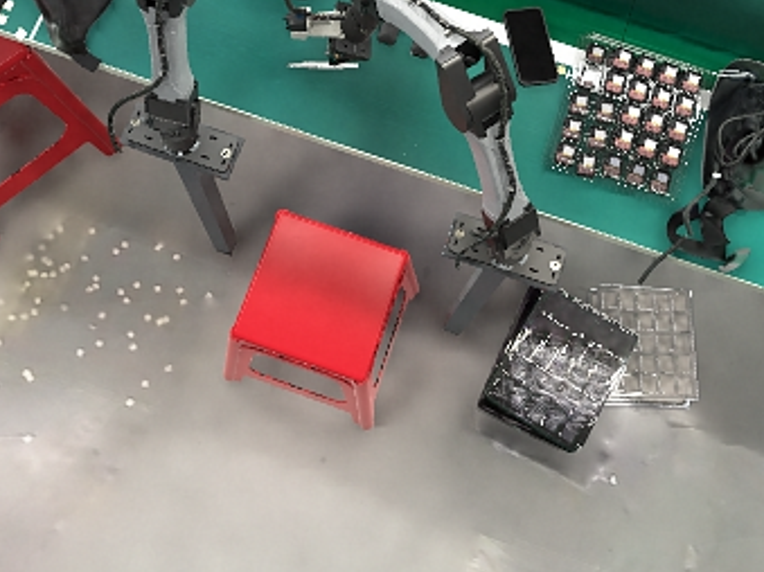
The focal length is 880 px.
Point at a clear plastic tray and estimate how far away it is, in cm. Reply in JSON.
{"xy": [584, 124], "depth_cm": 163.8}
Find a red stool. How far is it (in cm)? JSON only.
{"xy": [298, 309], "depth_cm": 180.8}
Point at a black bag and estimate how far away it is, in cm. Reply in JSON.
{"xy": [751, 104], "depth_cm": 163.4}
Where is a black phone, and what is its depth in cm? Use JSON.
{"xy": [535, 37], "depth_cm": 169.8}
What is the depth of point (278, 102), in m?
1.650
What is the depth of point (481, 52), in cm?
127.3
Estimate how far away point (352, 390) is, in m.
1.881
